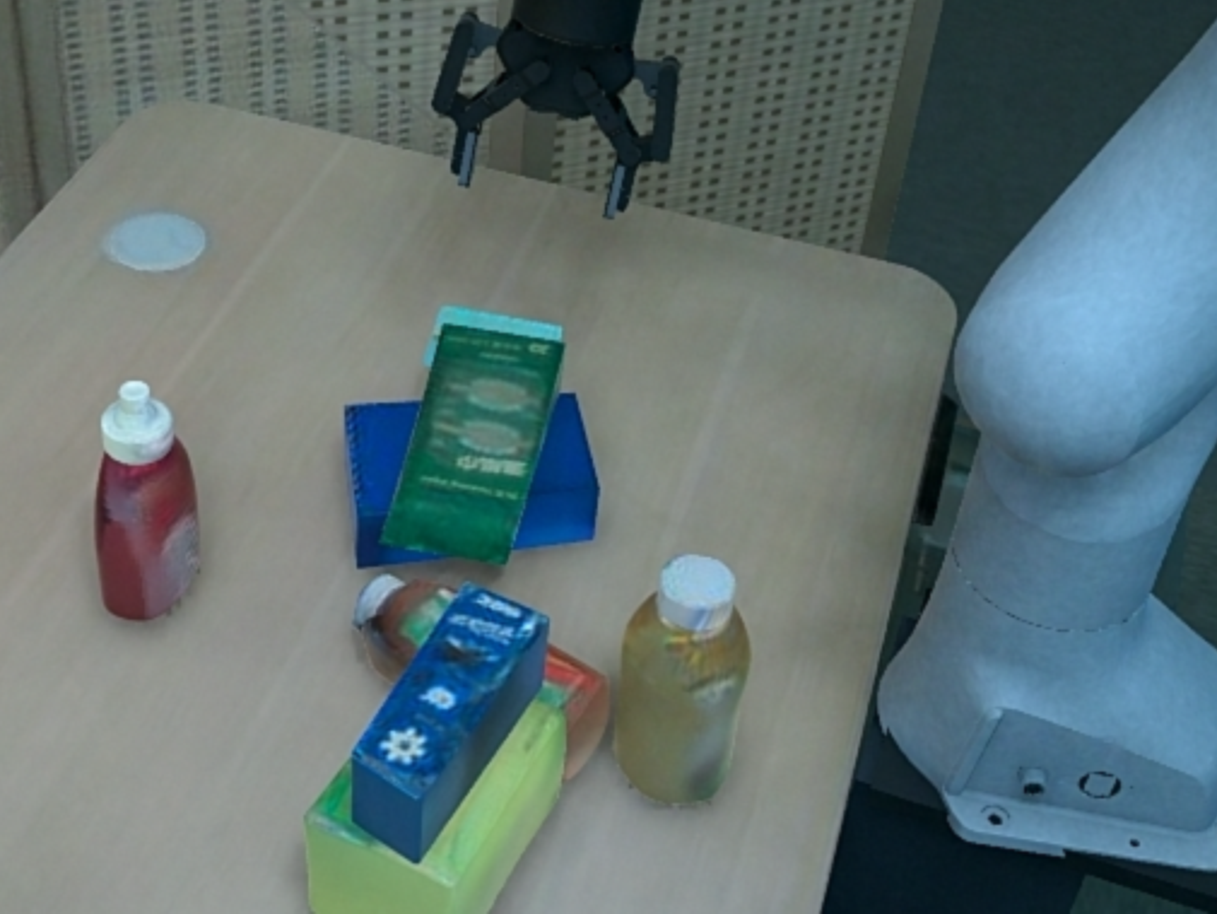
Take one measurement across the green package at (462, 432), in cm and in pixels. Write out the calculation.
Actual span ≈ 7.9 cm
Edge pixels: (417, 421), (539, 452)
Apparent span = √((539 - 417)² + (452 - 421)²) = 126 px
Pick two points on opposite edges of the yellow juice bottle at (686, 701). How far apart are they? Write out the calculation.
Actual span ≈ 6.8 cm
Edge pixels: (619, 689), (739, 712)
Apparent span = √((739 - 619)² + (712 - 689)²) = 122 px
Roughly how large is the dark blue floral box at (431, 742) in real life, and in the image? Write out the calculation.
Actual span ≈ 14.4 cm
Edge pixels: (370, 834), (522, 605)
Apparent span = √((522 - 370)² + (834 - 605)²) = 275 px
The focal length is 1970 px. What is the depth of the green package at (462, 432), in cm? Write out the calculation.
Distance = focal length × actual span / apparent span = 1970 × 7.9 / 126 = 123.5 cm
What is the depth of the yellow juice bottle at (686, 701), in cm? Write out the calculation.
Distance = focal length × actual span / apparent span = 1970 × 6.8 / 122 = 109.8 cm
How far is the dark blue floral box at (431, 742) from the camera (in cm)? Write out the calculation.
Distance = focal length × actual span / apparent span = 1970 × 14.4 / 275 = 103.2 cm
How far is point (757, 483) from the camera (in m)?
1.333
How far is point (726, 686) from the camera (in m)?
1.064
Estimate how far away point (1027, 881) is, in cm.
115.6
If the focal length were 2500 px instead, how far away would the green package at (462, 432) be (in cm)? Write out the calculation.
Distance = focal length × actual span / apparent span = 2500 × 7.9 / 126 = 156.7 cm
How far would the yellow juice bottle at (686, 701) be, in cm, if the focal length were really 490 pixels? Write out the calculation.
Distance = focal length × actual span / apparent span = 490 × 6.8 / 122 = 27.3 cm
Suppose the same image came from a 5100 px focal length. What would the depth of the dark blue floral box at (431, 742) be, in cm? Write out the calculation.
Distance = focal length × actual span / apparent span = 5100 × 14.4 / 275 = 267.1 cm
